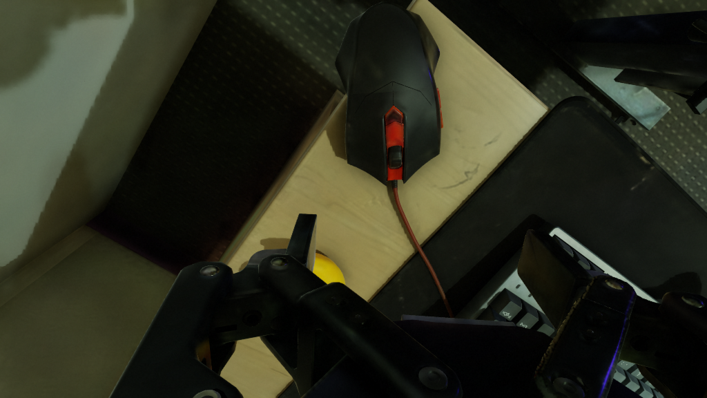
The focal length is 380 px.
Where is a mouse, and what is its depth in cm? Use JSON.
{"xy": [379, 144], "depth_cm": 26.0}
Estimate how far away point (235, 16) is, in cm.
94.8
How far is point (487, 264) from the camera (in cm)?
32.8
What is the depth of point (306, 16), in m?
0.949
